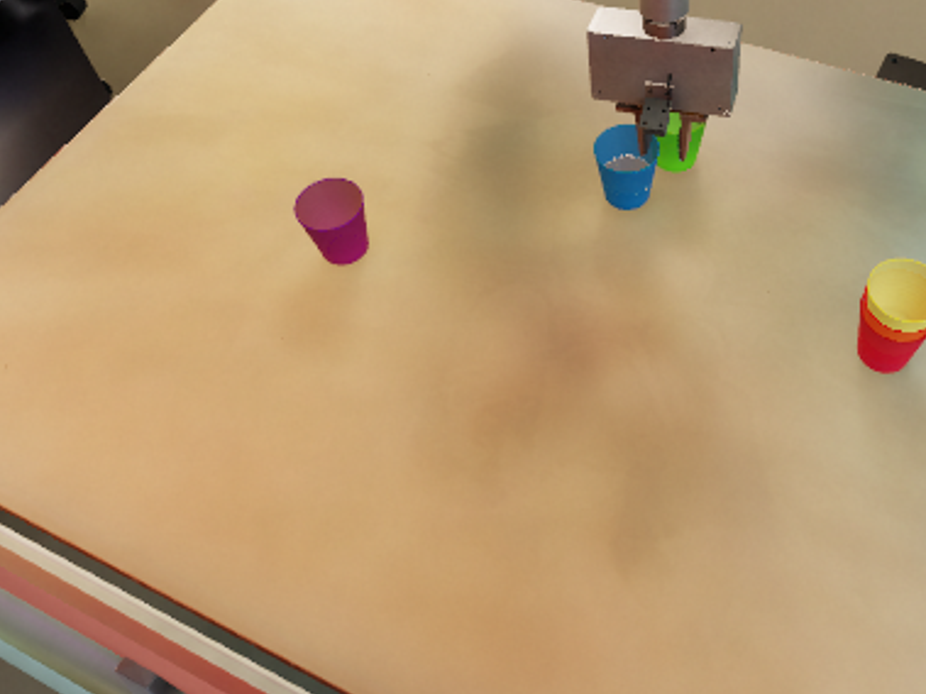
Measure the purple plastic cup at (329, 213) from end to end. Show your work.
True span ≈ 9.5 cm
Endpoints: (325, 178), (335, 263)
Span in pixels = √((335 - 325)² + (263 - 178)²) = 86 px
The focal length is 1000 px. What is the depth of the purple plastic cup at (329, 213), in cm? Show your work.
Depth = focal length × true span / span in pixels = 1000 × 9.5 / 86 = 110.5 cm
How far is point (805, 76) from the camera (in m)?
1.307
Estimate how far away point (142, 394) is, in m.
1.041
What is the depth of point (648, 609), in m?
0.895
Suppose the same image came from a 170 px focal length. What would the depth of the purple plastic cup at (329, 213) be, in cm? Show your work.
Depth = focal length × true span / span in pixels = 170 × 9.5 / 86 = 18.8 cm
